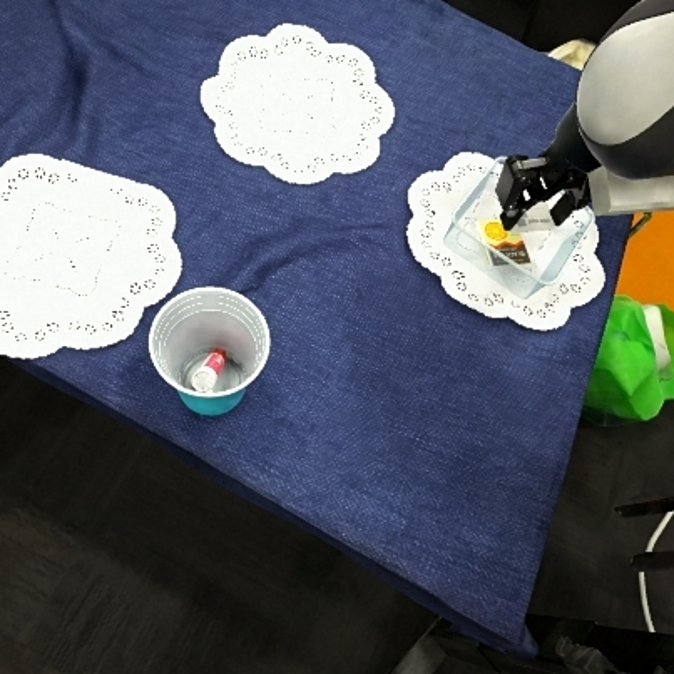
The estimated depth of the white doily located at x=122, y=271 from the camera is 57.9 cm.
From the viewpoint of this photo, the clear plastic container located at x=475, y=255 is 63.8 cm away.
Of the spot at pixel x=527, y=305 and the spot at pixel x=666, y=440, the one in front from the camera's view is the spot at pixel x=527, y=305.
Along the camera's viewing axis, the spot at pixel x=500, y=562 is 54.0 cm out.
